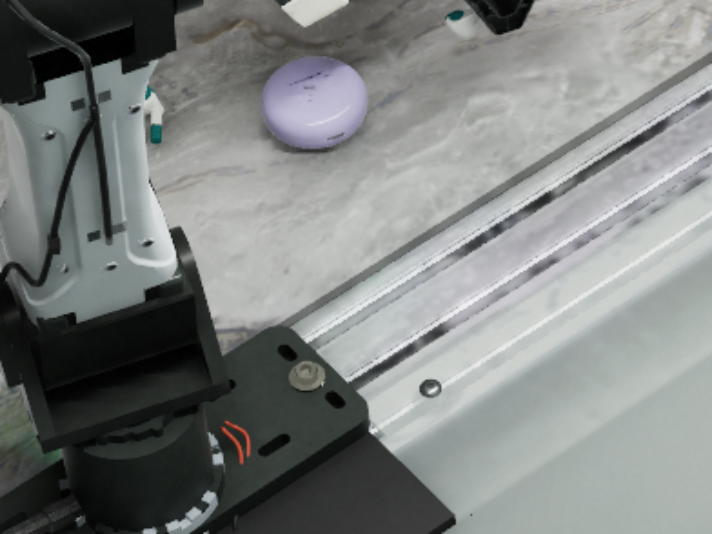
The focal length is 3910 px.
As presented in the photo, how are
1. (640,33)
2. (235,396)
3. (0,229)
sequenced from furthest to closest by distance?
(640,33) → (235,396) → (0,229)

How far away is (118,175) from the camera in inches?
58.04

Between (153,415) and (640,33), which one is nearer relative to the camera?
(153,415)

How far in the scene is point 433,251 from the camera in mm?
1773

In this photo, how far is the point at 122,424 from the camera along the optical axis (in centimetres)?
161.3

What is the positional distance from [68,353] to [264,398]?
0.15 metres

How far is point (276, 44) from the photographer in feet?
6.11

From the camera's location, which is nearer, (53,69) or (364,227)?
(53,69)

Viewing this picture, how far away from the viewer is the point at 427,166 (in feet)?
5.93

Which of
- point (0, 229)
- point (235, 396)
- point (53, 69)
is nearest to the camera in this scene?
point (53, 69)

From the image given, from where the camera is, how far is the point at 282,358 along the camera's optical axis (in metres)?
1.72

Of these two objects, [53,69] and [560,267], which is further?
[560,267]

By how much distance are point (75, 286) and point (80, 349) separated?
48 mm

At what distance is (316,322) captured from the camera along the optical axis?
5.750 feet

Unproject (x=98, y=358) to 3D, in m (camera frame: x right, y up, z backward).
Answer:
(-0.105, -0.037, -1.592)

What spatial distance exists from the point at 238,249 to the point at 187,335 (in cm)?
18.6

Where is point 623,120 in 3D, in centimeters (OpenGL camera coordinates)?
(12.5, 6.8, -181.5)

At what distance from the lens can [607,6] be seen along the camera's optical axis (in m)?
1.86

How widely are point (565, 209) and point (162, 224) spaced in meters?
0.28

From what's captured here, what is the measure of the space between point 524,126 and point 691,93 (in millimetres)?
80

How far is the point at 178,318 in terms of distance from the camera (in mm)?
1586

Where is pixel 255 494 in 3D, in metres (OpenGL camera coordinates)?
(-0.043, -0.097, -1.670)

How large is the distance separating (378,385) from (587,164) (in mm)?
159
